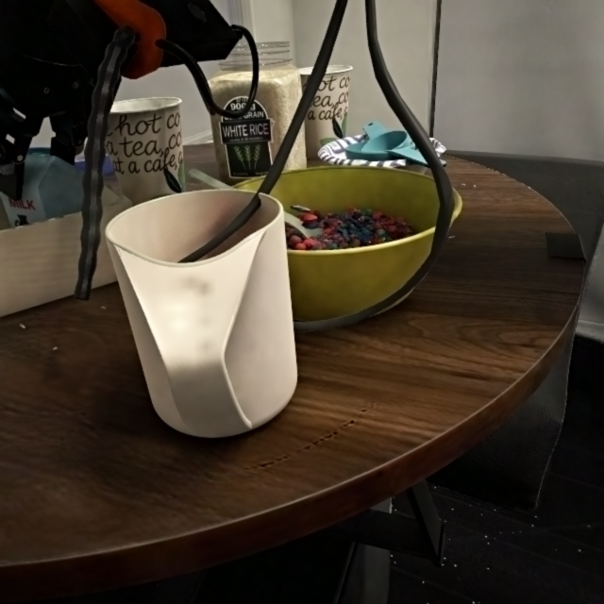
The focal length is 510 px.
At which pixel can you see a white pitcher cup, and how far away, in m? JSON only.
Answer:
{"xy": [220, 309], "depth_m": 0.192}

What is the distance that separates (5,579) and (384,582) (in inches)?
40.55

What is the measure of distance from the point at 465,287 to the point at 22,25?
34.3 centimetres

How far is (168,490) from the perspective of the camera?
0.739 feet

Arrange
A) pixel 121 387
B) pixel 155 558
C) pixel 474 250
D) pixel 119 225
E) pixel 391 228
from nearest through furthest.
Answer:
pixel 155 558
pixel 119 225
pixel 121 387
pixel 391 228
pixel 474 250

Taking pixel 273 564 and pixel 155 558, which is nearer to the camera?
pixel 155 558

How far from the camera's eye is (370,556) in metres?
0.834

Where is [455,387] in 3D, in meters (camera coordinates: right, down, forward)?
(0.082, 0.046, 0.273)

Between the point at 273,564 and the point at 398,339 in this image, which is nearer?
the point at 398,339

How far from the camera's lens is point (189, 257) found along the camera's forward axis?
0.258 metres

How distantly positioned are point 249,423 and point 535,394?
1187 millimetres

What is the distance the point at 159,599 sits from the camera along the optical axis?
601 millimetres

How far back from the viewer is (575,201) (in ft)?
5.426

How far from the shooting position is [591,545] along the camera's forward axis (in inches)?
52.01

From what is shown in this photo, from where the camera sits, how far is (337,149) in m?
0.641

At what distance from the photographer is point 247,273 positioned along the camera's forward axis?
198 mm

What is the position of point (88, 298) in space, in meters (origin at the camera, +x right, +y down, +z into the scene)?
(-0.113, -0.002, 0.268)

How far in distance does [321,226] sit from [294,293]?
0.365 ft
